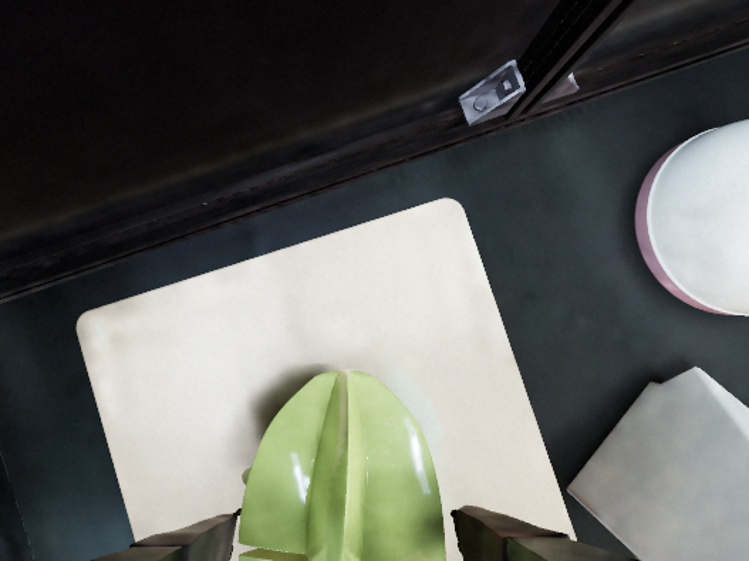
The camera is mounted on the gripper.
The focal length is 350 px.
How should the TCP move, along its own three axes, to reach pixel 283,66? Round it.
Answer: left: 0.03 metres, up: 0.16 metres and forward: 0.03 metres
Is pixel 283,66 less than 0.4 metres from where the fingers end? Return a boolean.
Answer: true
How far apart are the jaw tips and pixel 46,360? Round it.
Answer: around 0.24 metres
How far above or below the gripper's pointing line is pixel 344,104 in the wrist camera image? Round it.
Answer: up: 0.17 metres
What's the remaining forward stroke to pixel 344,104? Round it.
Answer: around 0.08 metres
